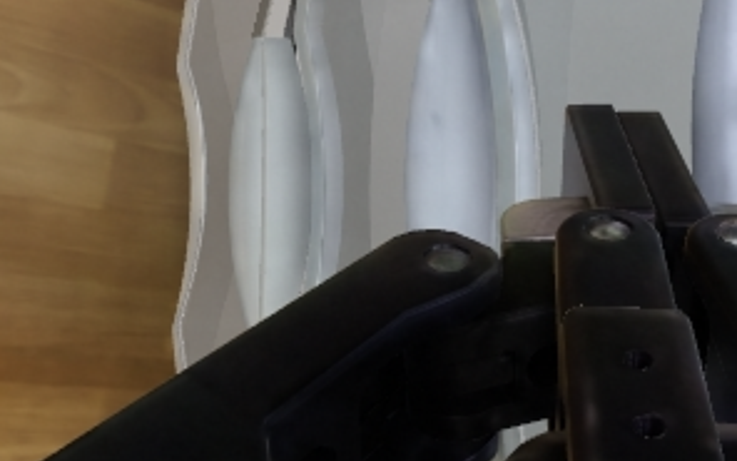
Prompt: Quick sanity check: the spot at column 481, row 58 more than 350 millimeters out from the camera? True or false?
Response: False.

Prompt: Is the spot at column 427, row 240 nearer the camera than the spot at column 275, row 95, or is it the reverse?
Response: spot at column 427, row 240

Prompt: What is the depth value of the spot at column 481, row 434? Answer in millimeters. Leave out the unit.
Response: 126

Prompt: I'd like to know the distance between the spot at column 377, row 317 and the spot at column 275, row 95. Answer in millimeters. Leave out the unit.
Response: 197

Prompt: How far is the spot at column 481, row 434 located from the spot at column 88, row 80? Answer in millimeters. Leave out the unit.
Response: 313

Prompt: Of the spot at column 282, row 235 and the spot at column 88, row 80, which one is farther from the camera?
Response: spot at column 88, row 80

Prompt: quick q: the spot at column 377, row 317 under 200 millimeters from the cam? True or false?
Response: True.

